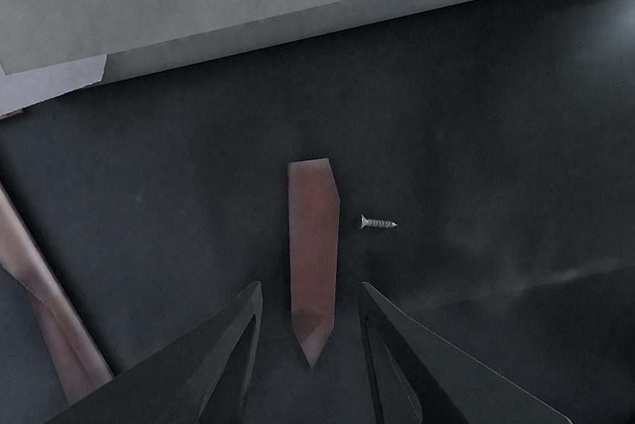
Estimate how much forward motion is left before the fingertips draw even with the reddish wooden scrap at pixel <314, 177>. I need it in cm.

Roughly 3.1 cm.

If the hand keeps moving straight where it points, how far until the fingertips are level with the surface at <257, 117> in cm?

Roughly 4.4 cm.

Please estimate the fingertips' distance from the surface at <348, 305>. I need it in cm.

It measures 2.8 cm.

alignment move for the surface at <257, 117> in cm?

About 2.4 cm left and 7.0 cm up.

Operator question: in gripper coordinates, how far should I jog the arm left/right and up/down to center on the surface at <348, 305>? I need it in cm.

The in-plane displacement from the gripper axis to the surface at <348, 305> amounts to 2.0 cm right and 1.8 cm down.

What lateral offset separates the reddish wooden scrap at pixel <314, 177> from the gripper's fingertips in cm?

Roughly 0.2 cm right for the reddish wooden scrap at pixel <314, 177>.

